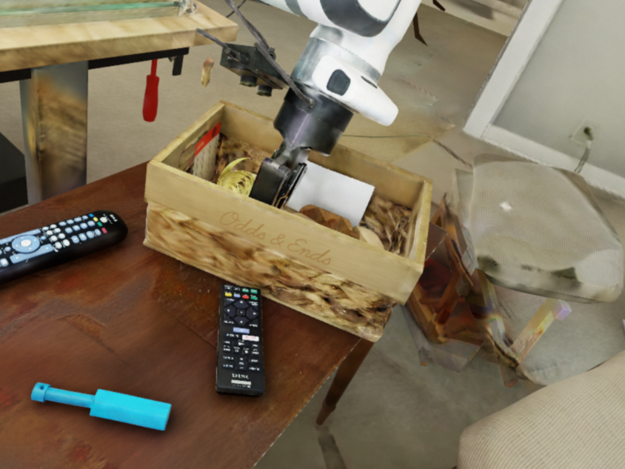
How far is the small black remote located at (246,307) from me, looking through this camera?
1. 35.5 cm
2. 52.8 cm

2.

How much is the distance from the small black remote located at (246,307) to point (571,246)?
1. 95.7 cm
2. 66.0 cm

1.

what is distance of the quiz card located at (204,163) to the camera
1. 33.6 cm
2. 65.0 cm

2.

